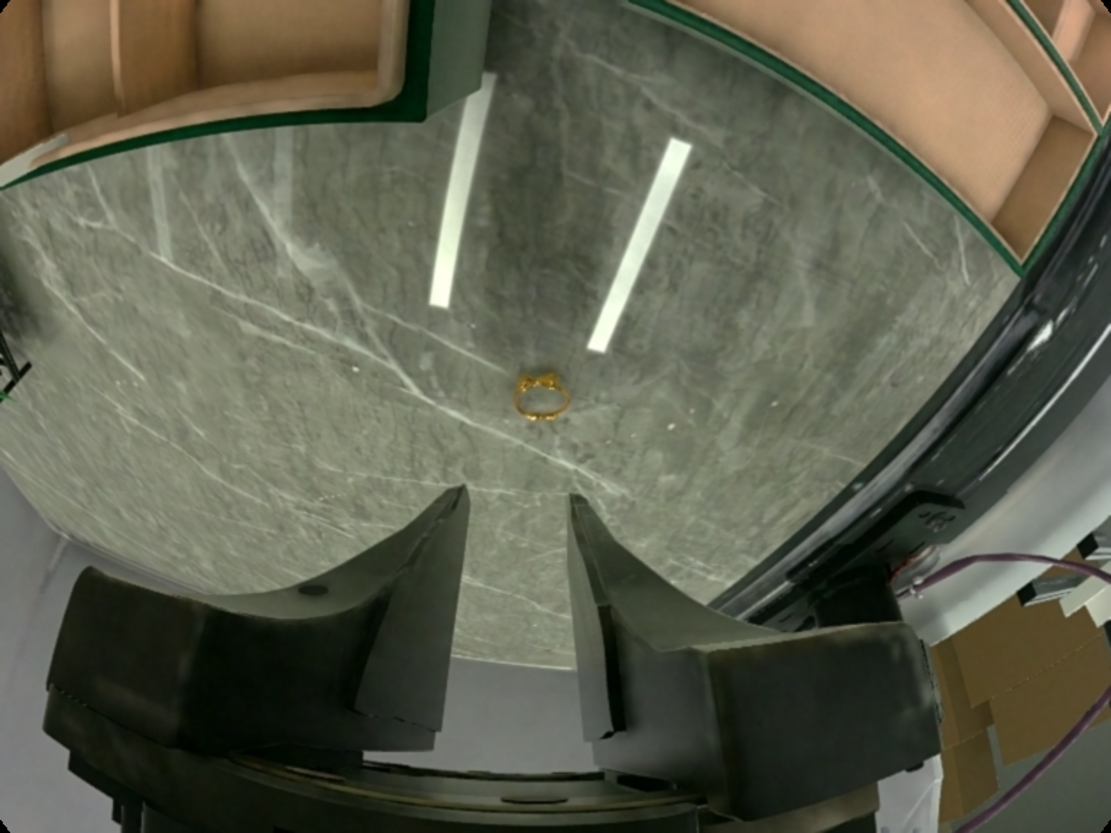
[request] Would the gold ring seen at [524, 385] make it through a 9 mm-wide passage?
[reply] No.
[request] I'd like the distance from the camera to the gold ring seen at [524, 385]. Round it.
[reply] 7 in.
